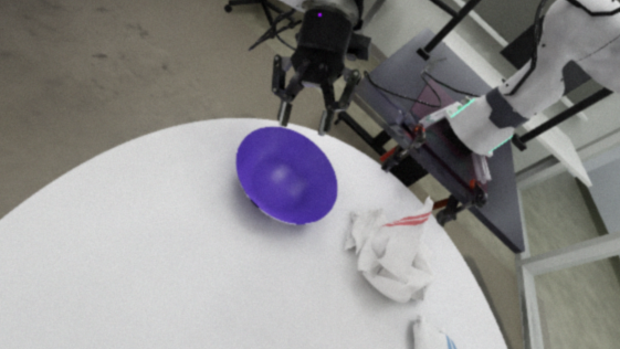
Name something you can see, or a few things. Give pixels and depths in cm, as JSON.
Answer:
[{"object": "purple dish", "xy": [308, 191], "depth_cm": 55.2}]

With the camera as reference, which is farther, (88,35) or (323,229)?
(88,35)

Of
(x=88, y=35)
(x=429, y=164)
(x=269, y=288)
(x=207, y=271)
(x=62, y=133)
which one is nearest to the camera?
(x=207, y=271)

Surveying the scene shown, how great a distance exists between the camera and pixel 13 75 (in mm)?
1113

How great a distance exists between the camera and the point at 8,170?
37.84 inches

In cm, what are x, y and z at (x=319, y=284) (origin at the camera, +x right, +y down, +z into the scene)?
(2.0, 18.2, 47.6)

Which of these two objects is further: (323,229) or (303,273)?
(323,229)

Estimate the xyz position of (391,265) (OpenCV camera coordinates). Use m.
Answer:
(0.134, 0.145, 0.451)

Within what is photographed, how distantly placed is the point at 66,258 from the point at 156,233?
92 millimetres

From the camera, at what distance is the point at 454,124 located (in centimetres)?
75.4

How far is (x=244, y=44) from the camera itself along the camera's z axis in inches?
77.09

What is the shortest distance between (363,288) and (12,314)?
1.491ft

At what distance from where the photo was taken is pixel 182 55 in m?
1.61

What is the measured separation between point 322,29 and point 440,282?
577 mm

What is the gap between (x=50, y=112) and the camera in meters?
1.11

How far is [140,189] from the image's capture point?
16.19 inches

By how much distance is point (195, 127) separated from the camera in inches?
20.03

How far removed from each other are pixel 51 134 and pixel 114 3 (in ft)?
3.13
